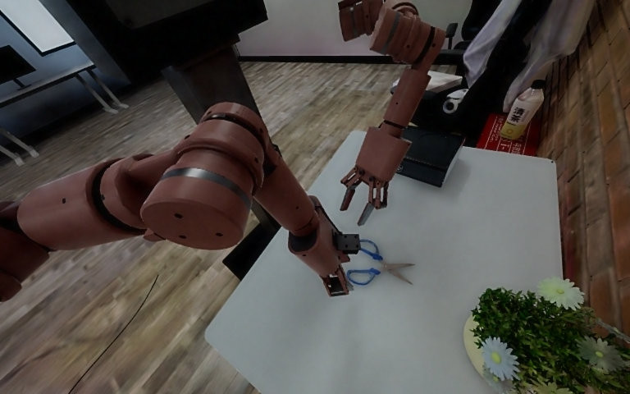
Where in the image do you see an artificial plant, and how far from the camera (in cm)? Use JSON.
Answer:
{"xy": [506, 340], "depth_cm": 26.0}

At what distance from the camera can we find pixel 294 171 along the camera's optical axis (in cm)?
193.0

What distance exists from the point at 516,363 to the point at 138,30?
2.043ft

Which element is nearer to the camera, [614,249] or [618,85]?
[614,249]

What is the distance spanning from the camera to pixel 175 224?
12.3 cm

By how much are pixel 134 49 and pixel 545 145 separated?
1279 millimetres

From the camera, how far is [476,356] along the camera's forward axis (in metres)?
0.342

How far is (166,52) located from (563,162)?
1.041 meters

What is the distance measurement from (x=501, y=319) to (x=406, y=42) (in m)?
0.409

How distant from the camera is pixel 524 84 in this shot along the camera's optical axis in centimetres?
97.6

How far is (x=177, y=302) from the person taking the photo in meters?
1.349

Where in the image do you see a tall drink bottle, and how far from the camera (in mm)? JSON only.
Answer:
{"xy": [528, 108], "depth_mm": 848}

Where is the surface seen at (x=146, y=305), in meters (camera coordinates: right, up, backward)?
(-1.078, -0.695, -1.376)

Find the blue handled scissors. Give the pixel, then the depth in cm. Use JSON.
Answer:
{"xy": [373, 272], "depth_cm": 48.2}

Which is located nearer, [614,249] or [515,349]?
[515,349]

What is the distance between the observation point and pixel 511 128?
934 mm

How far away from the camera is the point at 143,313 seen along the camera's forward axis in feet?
4.409

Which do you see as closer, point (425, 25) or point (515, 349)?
point (515, 349)

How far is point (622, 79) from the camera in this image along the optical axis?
0.529m

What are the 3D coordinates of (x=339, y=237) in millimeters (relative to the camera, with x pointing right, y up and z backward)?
(37, -62, -327)
